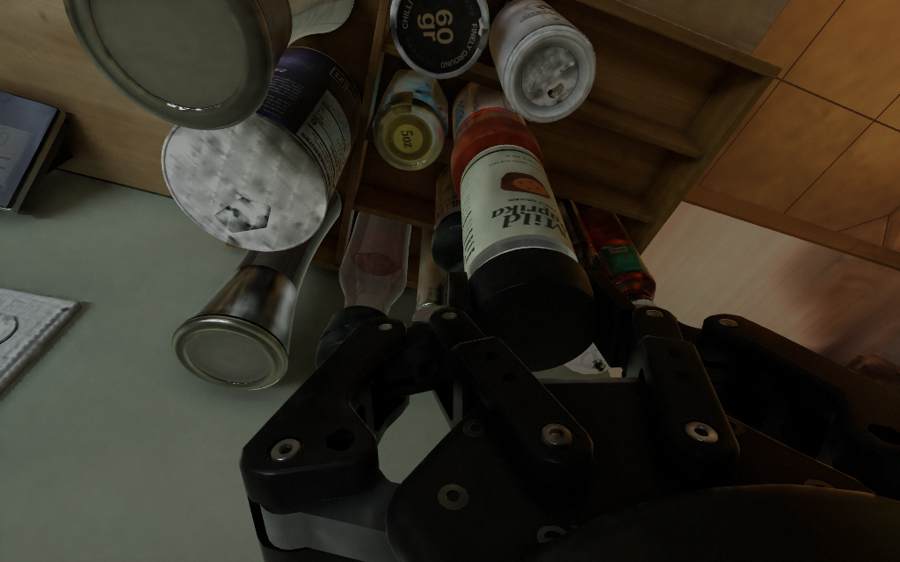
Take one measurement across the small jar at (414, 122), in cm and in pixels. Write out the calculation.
True span ≈ 4.9 cm
Opposite edges: (378, 109), (446, 134)
Apparent span = sqrt((446 - 378)^2 + (134 - 109)^2) = 72 px
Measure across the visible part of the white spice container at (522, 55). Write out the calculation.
True span ≈ 5.0 cm
Opposite edges: (497, 73), (588, 39)
Apparent span = sqrt((588 - 497)^2 + (73 - 39)^2) = 97 px
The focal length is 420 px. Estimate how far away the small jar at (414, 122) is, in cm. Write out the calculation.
Distance from the camera = focal length * true span / apparent span = 420 * 4.9 / 72 = 28.6 cm
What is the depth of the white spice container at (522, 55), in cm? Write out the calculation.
Distance from the camera = focal length * true span / apparent span = 420 * 5.0 / 97 = 21.6 cm
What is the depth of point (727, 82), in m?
0.32
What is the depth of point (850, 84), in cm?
121.5
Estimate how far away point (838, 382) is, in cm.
9.5
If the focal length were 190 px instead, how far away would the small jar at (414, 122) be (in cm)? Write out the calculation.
Distance from the camera = focal length * true span / apparent span = 190 * 4.9 / 72 = 12.9 cm
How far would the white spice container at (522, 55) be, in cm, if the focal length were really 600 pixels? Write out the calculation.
Distance from the camera = focal length * true span / apparent span = 600 * 5.0 / 97 = 30.9 cm
